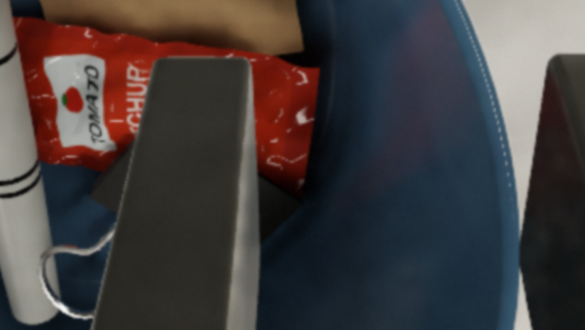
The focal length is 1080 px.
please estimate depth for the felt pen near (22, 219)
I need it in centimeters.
20.0cm.
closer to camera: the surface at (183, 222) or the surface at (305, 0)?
The surface at (183, 222).
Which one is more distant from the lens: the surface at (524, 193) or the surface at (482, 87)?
The surface at (524, 193).
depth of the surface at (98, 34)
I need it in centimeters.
18.9cm.
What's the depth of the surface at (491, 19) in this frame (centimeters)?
18.4cm.
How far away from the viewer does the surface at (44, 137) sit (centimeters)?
20.3cm.
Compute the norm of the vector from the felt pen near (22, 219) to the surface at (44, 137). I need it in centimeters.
1.6cm.
